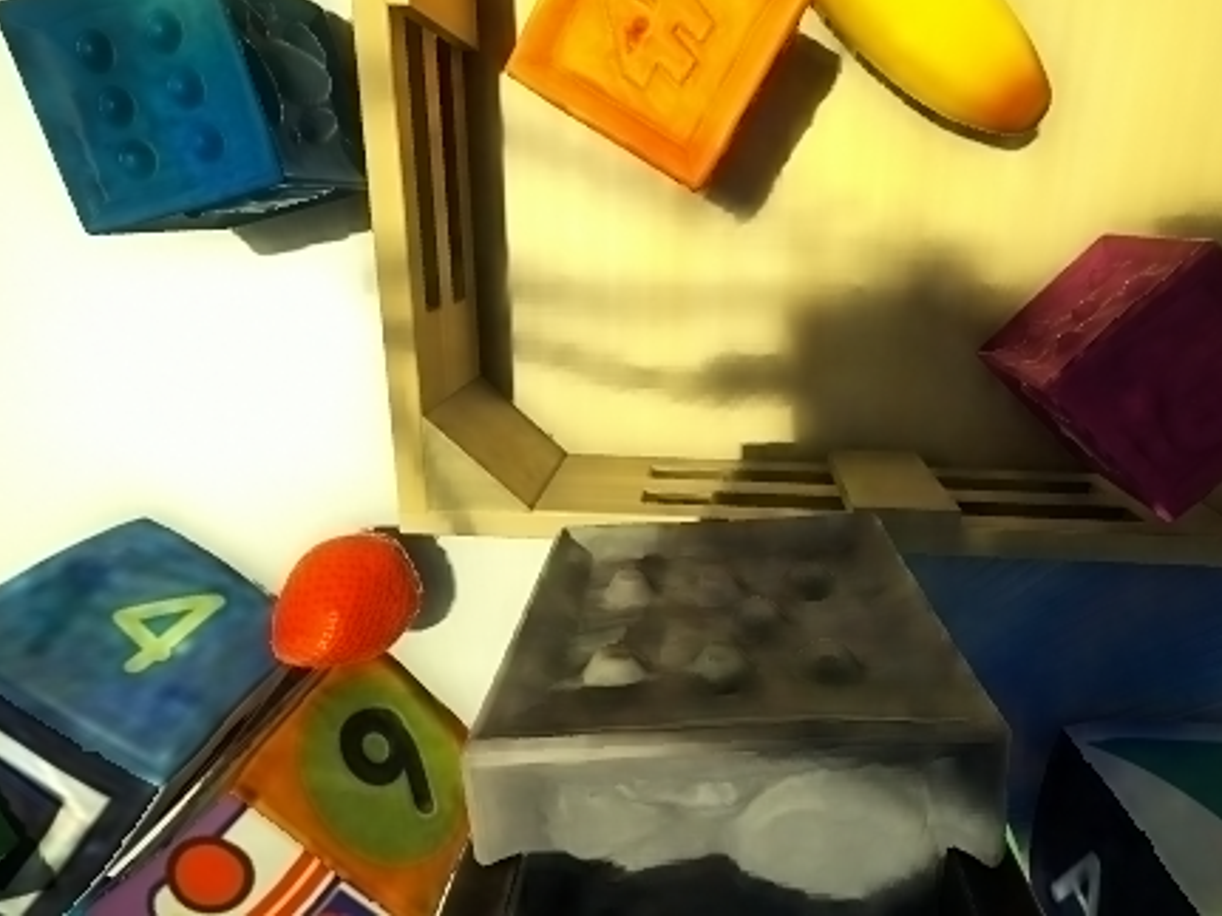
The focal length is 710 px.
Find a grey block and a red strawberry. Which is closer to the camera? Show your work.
Grey block: pixel (849, 744), depth ≈ 6.8 cm
Red strawberry: pixel (313, 611), depth ≈ 22.0 cm
Depths: 6.8 < 22.0
Closer to the camera: grey block
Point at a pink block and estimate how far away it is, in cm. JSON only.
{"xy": [1161, 387], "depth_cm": 18.2}
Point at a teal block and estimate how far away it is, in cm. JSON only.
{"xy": [242, 131], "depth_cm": 17.5}
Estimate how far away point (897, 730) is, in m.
0.068
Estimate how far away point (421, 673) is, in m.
0.275
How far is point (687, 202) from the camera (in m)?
0.223
